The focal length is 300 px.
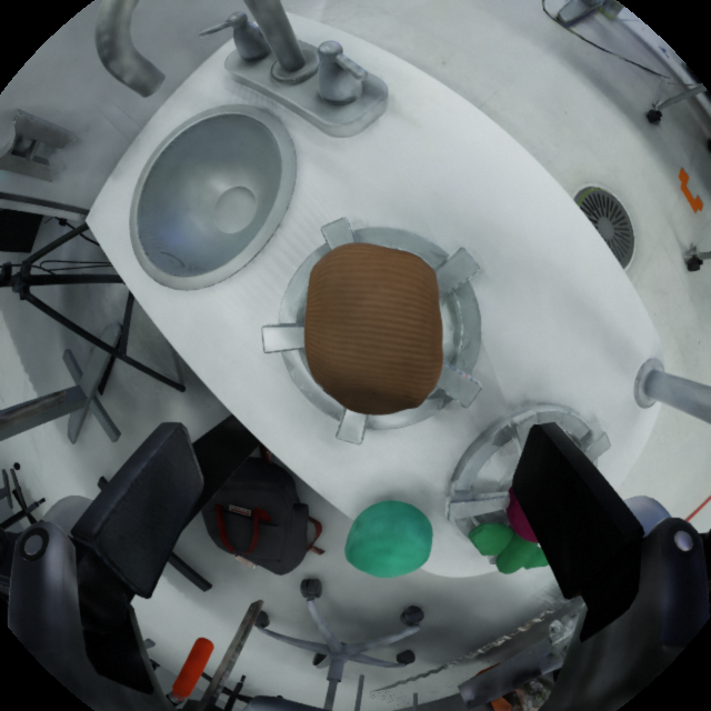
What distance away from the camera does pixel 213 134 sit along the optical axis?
20.4 cm

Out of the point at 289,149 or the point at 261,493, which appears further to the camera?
the point at 261,493

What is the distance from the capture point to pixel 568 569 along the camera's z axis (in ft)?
0.127

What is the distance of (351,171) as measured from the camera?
0.599 ft

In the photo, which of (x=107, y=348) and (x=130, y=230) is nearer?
(x=130, y=230)

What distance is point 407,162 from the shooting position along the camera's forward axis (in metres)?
0.177

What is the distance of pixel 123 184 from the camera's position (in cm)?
20.1

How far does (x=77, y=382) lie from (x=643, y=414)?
137.8 centimetres

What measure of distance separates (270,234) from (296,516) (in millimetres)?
714

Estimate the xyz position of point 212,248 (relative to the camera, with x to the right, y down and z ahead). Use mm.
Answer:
(-135, -101, 254)

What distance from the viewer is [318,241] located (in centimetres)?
19.3

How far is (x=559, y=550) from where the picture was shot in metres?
0.043

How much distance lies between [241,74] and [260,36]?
0.125 ft

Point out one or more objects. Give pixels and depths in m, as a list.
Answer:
- green ball [398,532]: 0.166 m
- gray sink bowl [218,178]: 0.244 m
- office chair [308,587]: 0.735 m
- tap knob [348,89]: 0.144 m
- brown toy [361,306]: 0.105 m
- tap spout [154,78]: 0.091 m

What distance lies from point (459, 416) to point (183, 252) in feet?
0.895

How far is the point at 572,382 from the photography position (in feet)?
0.615

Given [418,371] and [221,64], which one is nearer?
[418,371]

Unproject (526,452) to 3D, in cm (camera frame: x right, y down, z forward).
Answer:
(4.2, 2.4, 6.4)
